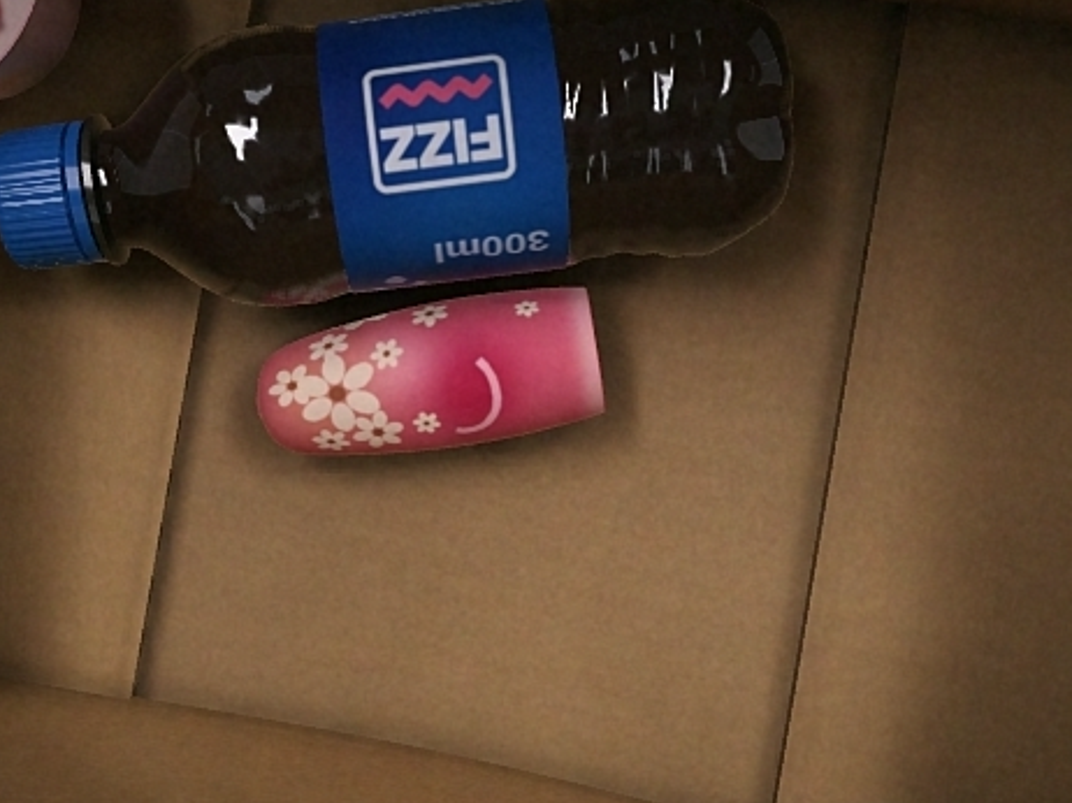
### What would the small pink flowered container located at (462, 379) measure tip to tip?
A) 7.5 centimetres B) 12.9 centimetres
A

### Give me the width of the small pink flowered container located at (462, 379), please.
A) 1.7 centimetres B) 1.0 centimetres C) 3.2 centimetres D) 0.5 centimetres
C

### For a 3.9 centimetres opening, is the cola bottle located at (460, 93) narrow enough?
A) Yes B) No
B

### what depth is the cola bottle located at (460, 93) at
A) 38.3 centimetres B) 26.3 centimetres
B

